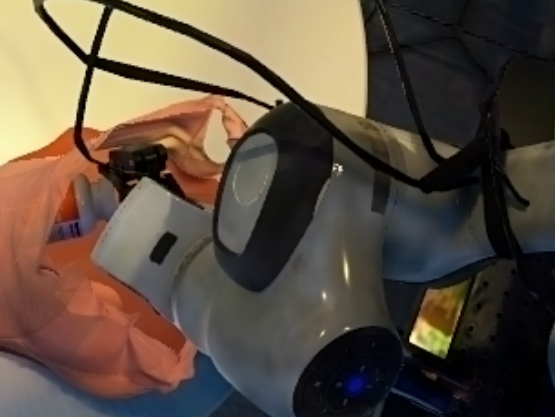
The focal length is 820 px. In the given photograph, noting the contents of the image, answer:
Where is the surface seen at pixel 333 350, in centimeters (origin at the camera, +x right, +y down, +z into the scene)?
(3.0, 7.3, 42.9)

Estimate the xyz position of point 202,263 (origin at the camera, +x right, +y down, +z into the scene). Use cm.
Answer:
(-4.6, 3.3, 51.8)

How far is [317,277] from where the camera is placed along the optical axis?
441mm

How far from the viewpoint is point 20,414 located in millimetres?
721

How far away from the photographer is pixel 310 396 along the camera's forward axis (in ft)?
1.424

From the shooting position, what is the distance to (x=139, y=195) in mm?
522

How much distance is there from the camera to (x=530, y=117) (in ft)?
3.099

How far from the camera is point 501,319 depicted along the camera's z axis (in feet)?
2.860

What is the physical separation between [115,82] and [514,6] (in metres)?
1.592

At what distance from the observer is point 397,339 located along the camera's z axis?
0.451 meters

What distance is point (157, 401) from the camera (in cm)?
73.9

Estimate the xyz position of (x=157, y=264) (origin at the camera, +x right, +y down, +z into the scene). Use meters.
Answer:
(-0.075, 0.035, 0.528)

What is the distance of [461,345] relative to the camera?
2.818 feet
